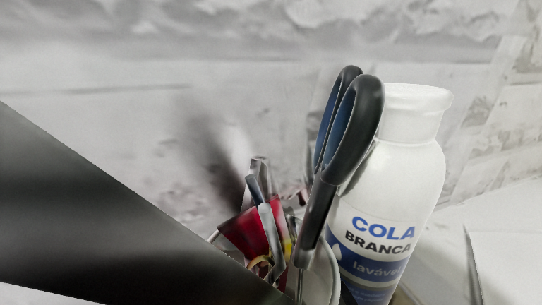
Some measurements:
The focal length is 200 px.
To center the gripper on point (x=491, y=247), go left or right? Answer: Right
How far in front of the end effector tip, along its axis, is point (x=404, y=304) in centimeters? Round it. Answer: Roughly 3 cm
From the hand camera, give point (x=404, y=304)'s vertical offset from the gripper centerline. (Unit: centimeters) Round it. Answer: Down by 4 cm
Do you need to move left to be aligned with point (x=537, y=289)? Reply YES or NO. Answer: NO
Where does point (x=537, y=289) lie vertically with respect to the gripper's line of approach, according to the wrist camera in centimeters? Round it. Answer: Down by 3 cm
